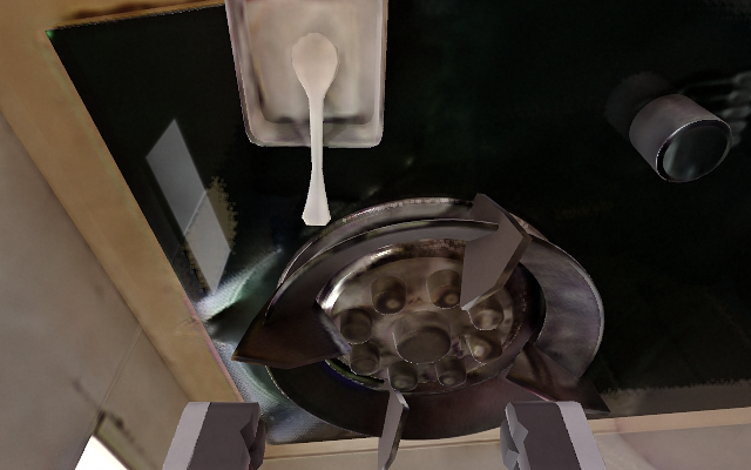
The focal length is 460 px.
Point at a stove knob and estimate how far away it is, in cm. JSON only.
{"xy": [684, 147], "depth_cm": 24.4}
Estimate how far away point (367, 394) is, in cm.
39.7
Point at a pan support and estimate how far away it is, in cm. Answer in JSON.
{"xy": [577, 322], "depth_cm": 32.5}
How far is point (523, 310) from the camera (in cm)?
36.3
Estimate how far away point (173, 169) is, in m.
0.286
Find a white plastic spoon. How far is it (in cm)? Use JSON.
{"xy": [312, 68], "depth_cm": 21.9}
